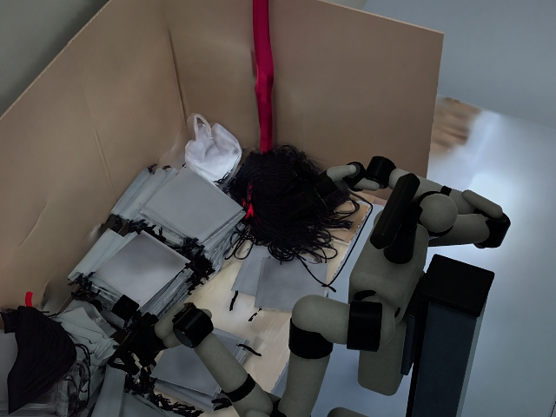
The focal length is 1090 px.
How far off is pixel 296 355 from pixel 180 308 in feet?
0.860

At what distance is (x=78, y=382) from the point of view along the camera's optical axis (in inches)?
93.27

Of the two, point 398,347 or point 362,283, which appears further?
point 398,347

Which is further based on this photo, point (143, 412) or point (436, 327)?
point (143, 412)

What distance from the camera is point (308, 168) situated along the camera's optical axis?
8.415 feet

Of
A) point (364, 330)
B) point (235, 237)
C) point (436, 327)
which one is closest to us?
point (364, 330)

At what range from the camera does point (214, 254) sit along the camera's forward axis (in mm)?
2759

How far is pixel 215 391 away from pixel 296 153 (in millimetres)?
710

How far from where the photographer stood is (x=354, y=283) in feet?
6.989

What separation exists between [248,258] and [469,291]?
80.2 centimetres

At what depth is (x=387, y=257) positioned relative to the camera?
2.141 m

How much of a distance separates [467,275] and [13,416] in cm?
99.5

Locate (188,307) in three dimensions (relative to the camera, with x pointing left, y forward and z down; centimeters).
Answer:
(18.0, 220.3, 20.1)

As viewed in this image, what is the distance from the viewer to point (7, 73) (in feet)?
7.565

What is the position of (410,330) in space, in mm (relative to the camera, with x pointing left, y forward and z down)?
(-271, 2230, 250)

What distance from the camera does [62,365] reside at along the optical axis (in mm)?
2266

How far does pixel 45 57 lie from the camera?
242.5 cm
